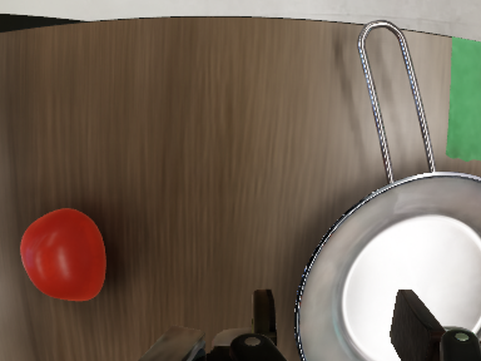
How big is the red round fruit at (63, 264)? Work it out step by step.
True size ≈ 4.3 cm
Edge pixels: (63, 208), (63, 299)
Size in the image = 299 − 208 = 91 px
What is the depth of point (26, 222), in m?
0.228
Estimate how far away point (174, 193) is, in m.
0.219
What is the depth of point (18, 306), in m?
0.244
